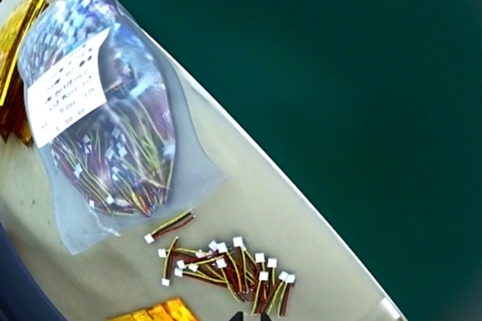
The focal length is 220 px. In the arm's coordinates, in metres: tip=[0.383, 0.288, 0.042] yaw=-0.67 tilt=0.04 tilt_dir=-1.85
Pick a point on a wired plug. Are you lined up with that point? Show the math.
Wired plug: pixel (264, 274)
Spot straight below the gripper: (253, 273)
Offset right in the image: about 0.008 m
Offset up in the image: about 0.003 m
Image right, in the arm's axes = (cos(yaw), sin(yaw)) = (cos(-0.67), sin(-0.67)) = (0.784, -0.621)
Image up, in the arm's axes = (-sin(yaw), cos(yaw)) = (0.621, 0.784)
Move = offset right * image right + offset up * image up = 0.008 * (0.784, -0.621) + 0.003 * (0.621, 0.784) = (0.008, -0.003) m
Goal = tip + move = (0.383, 0.288) + (0.008, -0.003) = (0.391, 0.285) m
Distance to move = sqrt(0.008^2 + (-0.003)^2) = 0.009 m
Lined up (within 0.02 m)? 0.009 < 0.02, so yes
